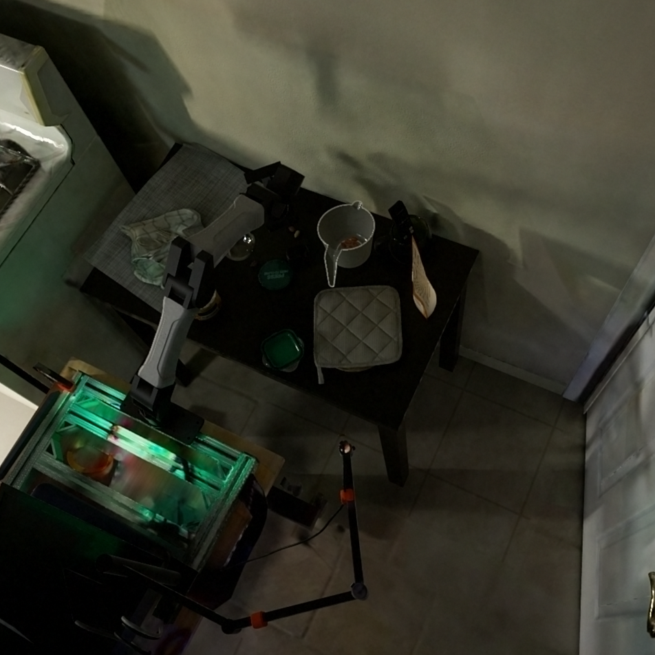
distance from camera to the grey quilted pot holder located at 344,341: 172 cm.
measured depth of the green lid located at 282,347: 171 cm.
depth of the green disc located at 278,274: 183 cm.
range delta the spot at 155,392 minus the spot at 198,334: -26 cm.
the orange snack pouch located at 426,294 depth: 168 cm.
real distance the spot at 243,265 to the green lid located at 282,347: 27 cm.
